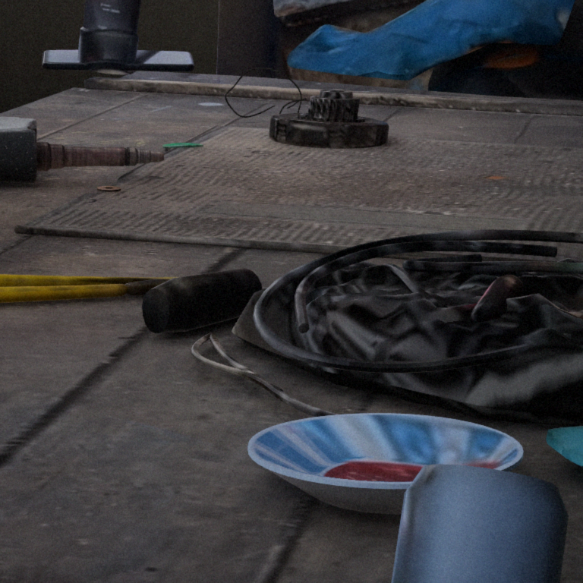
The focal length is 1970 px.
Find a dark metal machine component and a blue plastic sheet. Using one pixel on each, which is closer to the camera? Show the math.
Dark metal machine component: pixel (340, 131), depth ~ 175.1 cm
Blue plastic sheet: pixel (389, 45), depth ~ 233.0 cm
Comparison: 175.1 < 233.0
Closer to the camera: dark metal machine component
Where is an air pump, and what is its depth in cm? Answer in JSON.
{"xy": [108, 39], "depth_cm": 215.2}
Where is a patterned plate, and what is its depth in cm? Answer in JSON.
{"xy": [316, 451], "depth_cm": 82.4}
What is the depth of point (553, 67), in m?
2.39
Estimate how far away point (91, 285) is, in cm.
113.5
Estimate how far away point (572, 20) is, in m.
2.39
